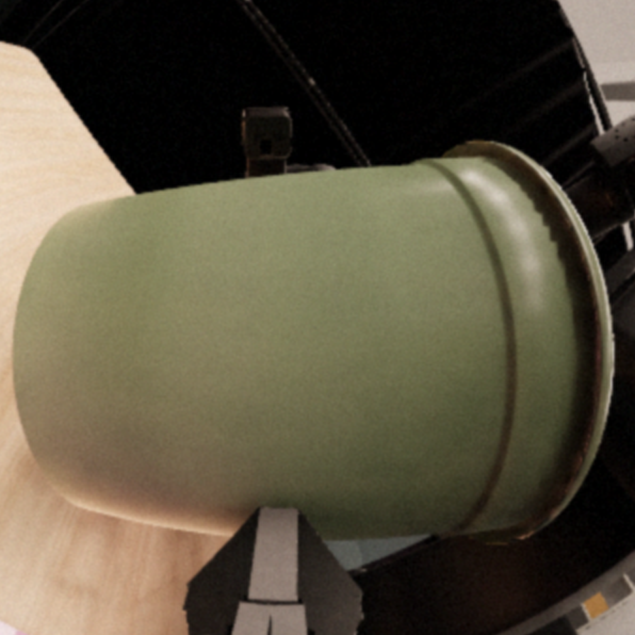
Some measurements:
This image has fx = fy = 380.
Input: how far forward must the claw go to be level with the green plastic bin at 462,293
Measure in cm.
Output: approx. 1.3 cm
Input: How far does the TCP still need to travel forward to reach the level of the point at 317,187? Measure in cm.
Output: approx. 5.0 cm
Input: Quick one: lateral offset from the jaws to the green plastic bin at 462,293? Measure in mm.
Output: right 54 mm
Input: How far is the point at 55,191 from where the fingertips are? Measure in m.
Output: approx. 0.385 m
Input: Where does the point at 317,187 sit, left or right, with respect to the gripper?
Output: right
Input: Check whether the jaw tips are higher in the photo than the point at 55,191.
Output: no
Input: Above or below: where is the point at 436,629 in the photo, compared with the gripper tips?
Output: below
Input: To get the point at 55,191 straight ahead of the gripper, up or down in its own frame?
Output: up
